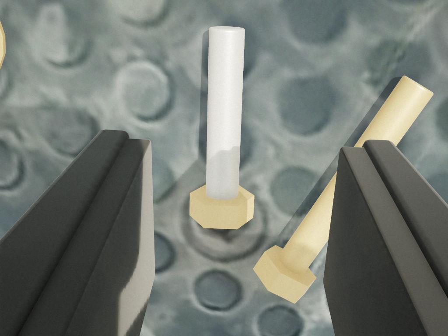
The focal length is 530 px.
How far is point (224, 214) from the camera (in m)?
0.126
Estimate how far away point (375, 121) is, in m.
0.124
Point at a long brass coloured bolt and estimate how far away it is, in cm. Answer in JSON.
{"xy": [296, 260], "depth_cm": 13.4}
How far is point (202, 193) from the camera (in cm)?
13.2
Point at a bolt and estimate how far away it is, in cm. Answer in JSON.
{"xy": [213, 197], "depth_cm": 12.8}
